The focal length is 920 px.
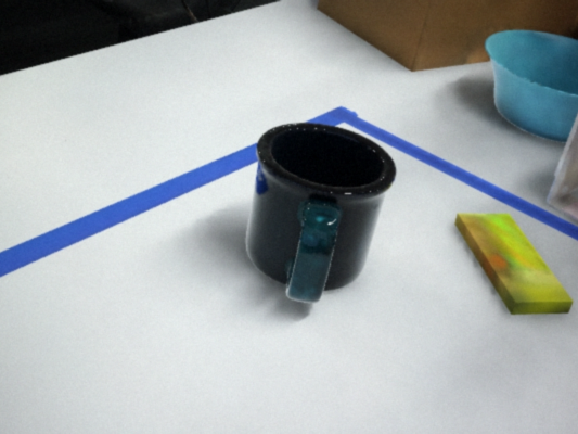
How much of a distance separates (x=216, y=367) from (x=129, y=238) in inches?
6.01

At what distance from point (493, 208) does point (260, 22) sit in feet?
1.44

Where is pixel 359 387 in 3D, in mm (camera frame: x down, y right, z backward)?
(113, 47, -611)

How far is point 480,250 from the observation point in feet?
2.49

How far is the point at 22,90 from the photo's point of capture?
0.88 metres

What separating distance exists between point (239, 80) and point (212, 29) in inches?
5.42

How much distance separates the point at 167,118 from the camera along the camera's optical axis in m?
0.88

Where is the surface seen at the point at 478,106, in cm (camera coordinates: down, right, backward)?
(-12.4, 21.4, -104.0)

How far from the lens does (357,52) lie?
1114mm

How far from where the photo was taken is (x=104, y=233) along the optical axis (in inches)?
27.80

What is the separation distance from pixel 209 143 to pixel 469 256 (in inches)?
10.26

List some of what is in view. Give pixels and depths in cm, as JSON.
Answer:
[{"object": "dark mug", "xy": [294, 218], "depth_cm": 65.6}, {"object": "yellow block", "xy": [535, 278], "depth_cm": 73.6}]

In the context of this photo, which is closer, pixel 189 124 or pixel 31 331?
pixel 31 331

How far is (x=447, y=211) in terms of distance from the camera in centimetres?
83.0

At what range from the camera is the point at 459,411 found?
609mm

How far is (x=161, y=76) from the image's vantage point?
3.150 ft

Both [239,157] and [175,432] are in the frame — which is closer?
[175,432]

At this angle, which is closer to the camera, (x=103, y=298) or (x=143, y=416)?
(x=143, y=416)
